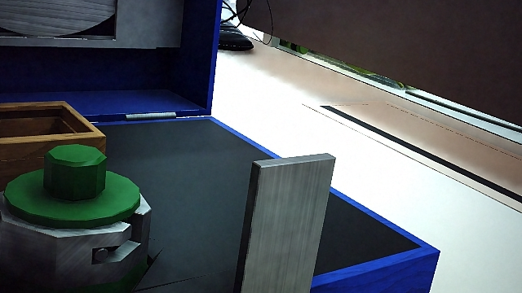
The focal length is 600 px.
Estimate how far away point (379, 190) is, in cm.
40.6
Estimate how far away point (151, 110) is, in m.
0.331
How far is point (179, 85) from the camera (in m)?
0.371
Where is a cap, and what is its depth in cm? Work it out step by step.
Pixel: (68, 172)
Opposite edges: (6, 186), (136, 186)
Size in pixels = 136 − 6 = 130 px
Actual size ≈ 3.7 cm
Depth = focal length × actual size ÷ size in pixels = 600 × 3.7 ÷ 130 = 17.1 cm
